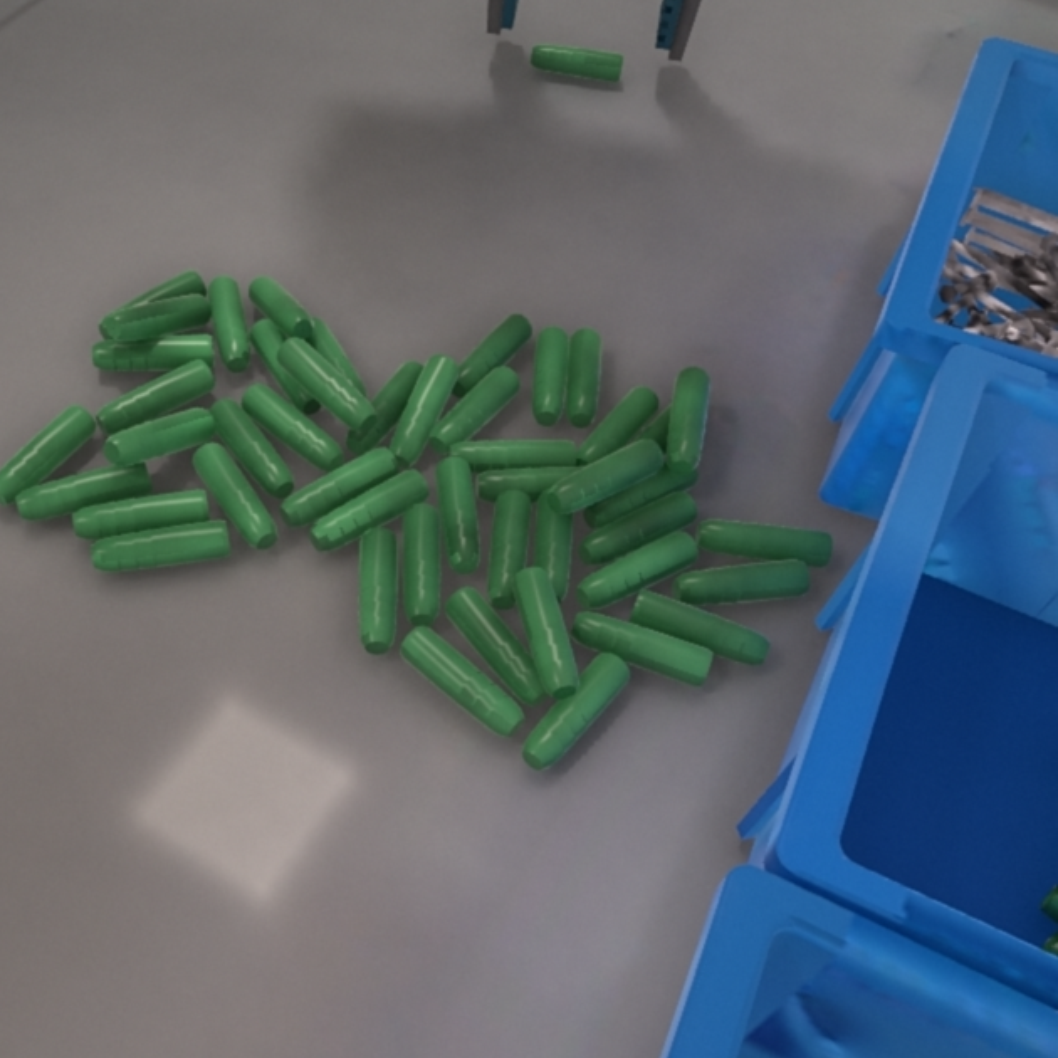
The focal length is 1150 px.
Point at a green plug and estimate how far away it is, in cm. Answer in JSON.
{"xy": [429, 538], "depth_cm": 20.6}
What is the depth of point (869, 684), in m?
0.145
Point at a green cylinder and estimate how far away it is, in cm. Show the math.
Location: (570, 64)
Edges: (530, 55), (621, 68)
Size in pixels = sqrt((621 - 530)^2 + (68 - 55)^2) = 92 px
Actual size ≈ 2.4 cm
Distance from the camera = focal length * actual size / size in pixels = 1150 * 2.4 / 92 = 30.0 cm
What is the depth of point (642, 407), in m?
0.228
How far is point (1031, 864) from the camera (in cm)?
18.2
